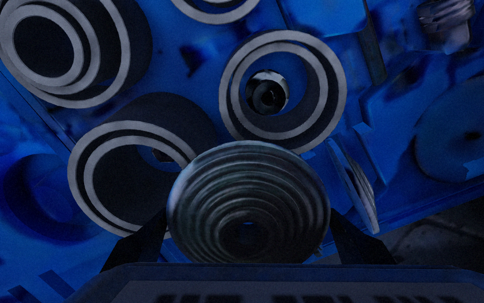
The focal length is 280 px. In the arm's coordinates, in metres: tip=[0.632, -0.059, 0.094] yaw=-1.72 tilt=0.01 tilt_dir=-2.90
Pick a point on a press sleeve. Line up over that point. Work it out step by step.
Press sleeve: at (279, 129)
Spot straight below the gripper: (245, 141)
Error right in the image: about 0.024 m
Error up in the image: about 0.022 m
Image right, in the arm's axes = (cos(yaw), sin(yaw)) = (cos(-1.72), sin(-1.72)) = (-0.149, -0.989)
Image up, in the arm's axes = (-sin(yaw), cos(yaw)) = (0.989, -0.149)
Move = error right * image right + error up * image up = 0.024 * (-0.149, -0.989) + 0.022 * (0.989, -0.149) = (0.018, -0.027) m
Target = tip + move = (0.632, -0.059) + (0.018, -0.027) = (0.650, -0.086) m
Length of the move = sqrt(0.018^2 + (-0.027)^2) = 0.032 m
Lined up before moving (within 0.02 m)? 0.032 >= 0.02, so no
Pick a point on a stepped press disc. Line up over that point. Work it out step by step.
Stepped press disc: at (364, 200)
Spot straight below the gripper: (245, 141)
Error right in the image: about 0.083 m
Error up in the image: about -0.020 m
Image right, in the arm's axes = (cos(yaw), sin(yaw)) = (cos(-1.72), sin(-1.72)) = (-0.149, -0.989)
Image up, in the arm's axes = (-sin(yaw), cos(yaw)) = (0.989, -0.149)
Move = error right * image right + error up * image up = 0.083 * (-0.149, -0.989) + (-0.020) * (0.989, -0.149) = (-0.032, -0.079) m
Target = tip + move = (0.632, -0.059) + (-0.032, -0.079) = (0.600, -0.138) m
Length of the move = sqrt((-0.032)^2 + (-0.079)^2) = 0.085 m
Lined up before moving (within 0.02 m)? 0.085 >= 0.02, so no
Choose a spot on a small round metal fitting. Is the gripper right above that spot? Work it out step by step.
Small round metal fitting: at (261, 85)
Spot straight below the gripper: (245, 141)
Error right in the image: about 0.011 m
Error up in the image: about 0.053 m
Image right, in the arm's axes = (cos(yaw), sin(yaw)) = (cos(-1.72), sin(-1.72)) = (-0.149, -0.989)
Image up, in the arm's axes = (-sin(yaw), cos(yaw)) = (0.989, -0.149)
Move = error right * image right + error up * image up = 0.011 * (-0.149, -0.989) + 0.053 * (0.989, -0.149) = (0.051, -0.019) m
Target = tip + move = (0.632, -0.059) + (0.051, -0.019) = (0.683, -0.078) m
Length of the move = sqrt(0.051^2 + (-0.019)^2) = 0.054 m
Lined up (within 0.02 m)? 0.054 >= 0.02, so no
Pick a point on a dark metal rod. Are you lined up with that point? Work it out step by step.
Dark metal rod: at (374, 61)
Spot straight below the gripper: (245, 141)
Error right in the image: about 0.094 m
Error up in the image: about 0.067 m
Image right, in the arm's axes = (cos(yaw), sin(yaw)) = (cos(-1.72), sin(-1.72)) = (-0.149, -0.989)
Image up, in the arm's axes = (-sin(yaw), cos(yaw)) = (0.989, -0.149)
Move = error right * image right + error up * image up = 0.094 * (-0.149, -0.989) + 0.067 * (0.989, -0.149) = (0.052, -0.103) m
Target = tip + move = (0.632, -0.059) + (0.052, -0.103) = (0.684, -0.162) m
Length of the move = sqrt(0.052^2 + (-0.103)^2) = 0.115 m
Lined up (within 0.02 m)? 0.115 >= 0.02, so no
